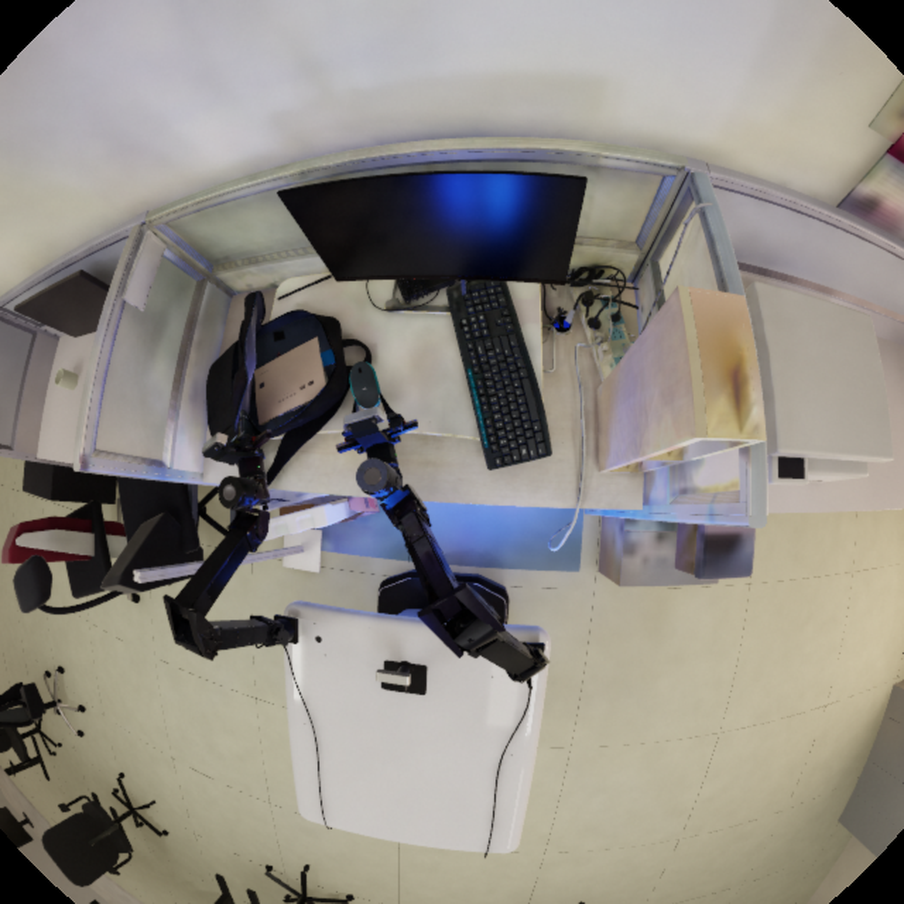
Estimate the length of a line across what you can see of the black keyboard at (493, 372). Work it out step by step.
True span ≈ 15.3 cm
Opposite edges: (466, 379), (532, 364)
Span in pixels = √((532 - 466)² + (379 - 364)²) = 68 px
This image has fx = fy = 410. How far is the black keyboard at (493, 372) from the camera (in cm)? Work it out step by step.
Distance = focal length · true span / span in pixels = 410 · 15.3 / 68 = 92.2 cm
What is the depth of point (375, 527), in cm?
172.8
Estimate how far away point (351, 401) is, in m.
0.95
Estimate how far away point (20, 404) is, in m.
1.10
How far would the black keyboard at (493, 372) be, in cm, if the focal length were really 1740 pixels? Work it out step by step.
Distance = focal length · true span / span in pixels = 1740 · 15.3 / 68 = 391.5 cm
